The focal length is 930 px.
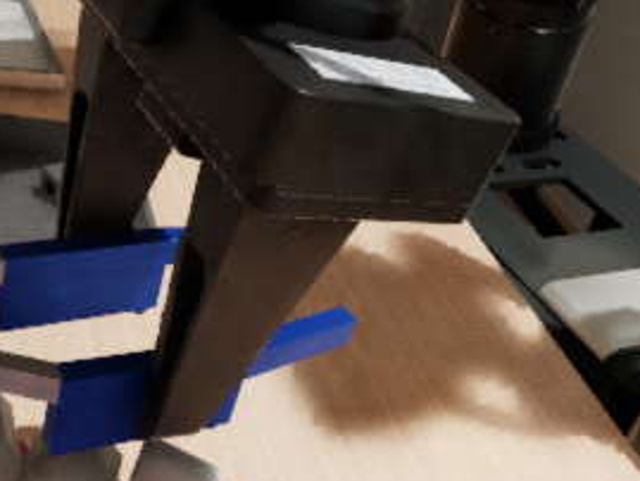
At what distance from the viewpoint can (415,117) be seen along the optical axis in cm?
14.1

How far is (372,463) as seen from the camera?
322 mm

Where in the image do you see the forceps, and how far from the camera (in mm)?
(65,277), 214 mm

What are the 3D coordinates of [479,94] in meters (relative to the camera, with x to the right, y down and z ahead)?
(0.026, -0.024, 0.160)

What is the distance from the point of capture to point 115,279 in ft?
0.734

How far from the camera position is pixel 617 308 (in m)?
0.477

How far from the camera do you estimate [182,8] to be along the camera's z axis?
0.478ft

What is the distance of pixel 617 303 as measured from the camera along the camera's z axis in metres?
0.481

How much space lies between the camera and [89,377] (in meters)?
0.179

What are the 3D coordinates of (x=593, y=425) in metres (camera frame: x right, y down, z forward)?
(0.109, 0.075, 0.384)

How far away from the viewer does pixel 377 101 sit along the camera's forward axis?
135 millimetres

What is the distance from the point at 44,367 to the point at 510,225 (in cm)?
39.5
